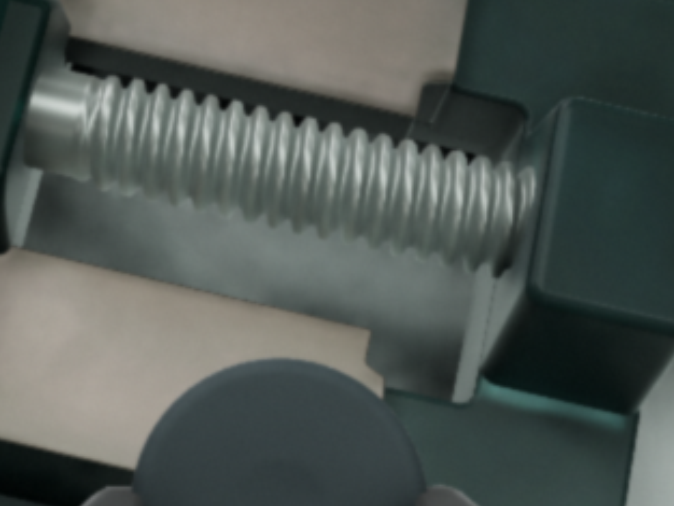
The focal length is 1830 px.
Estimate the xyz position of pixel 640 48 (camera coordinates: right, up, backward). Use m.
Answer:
(0.039, 0.027, -0.239)

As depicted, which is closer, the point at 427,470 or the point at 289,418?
the point at 289,418

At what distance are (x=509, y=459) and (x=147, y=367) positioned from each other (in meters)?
0.04

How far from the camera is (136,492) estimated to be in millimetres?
114

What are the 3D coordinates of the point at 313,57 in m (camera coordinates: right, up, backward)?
(-0.003, 0.025, -0.230)

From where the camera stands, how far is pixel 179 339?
21.7cm

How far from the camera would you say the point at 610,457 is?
0.22 metres

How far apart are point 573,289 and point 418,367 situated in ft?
0.15

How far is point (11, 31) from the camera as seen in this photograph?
210mm

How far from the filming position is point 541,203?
207mm

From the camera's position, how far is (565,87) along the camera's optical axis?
0.775 ft

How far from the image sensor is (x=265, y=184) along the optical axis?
21.3 centimetres

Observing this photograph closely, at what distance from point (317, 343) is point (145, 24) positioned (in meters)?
0.05

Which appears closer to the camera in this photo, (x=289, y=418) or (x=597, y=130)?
(x=289, y=418)

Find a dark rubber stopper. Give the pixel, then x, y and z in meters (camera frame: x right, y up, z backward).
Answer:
(321, 470), at (-0.001, -0.014, -0.115)

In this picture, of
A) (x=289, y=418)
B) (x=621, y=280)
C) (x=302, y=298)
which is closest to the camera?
(x=289, y=418)

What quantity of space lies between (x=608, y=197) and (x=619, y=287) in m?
0.01

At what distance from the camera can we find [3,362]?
8.42 inches
